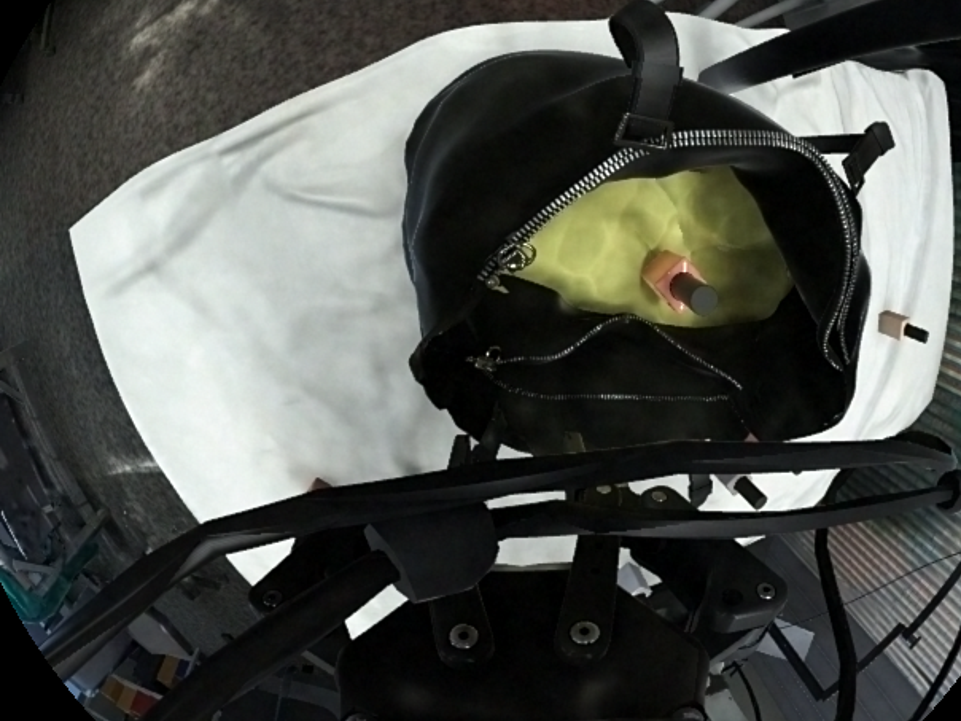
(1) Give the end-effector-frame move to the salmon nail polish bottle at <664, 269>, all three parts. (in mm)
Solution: right by 92, up by 72, forward by 84
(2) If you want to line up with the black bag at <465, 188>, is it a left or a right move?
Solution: left
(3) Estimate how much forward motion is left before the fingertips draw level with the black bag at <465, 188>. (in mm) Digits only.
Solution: 13
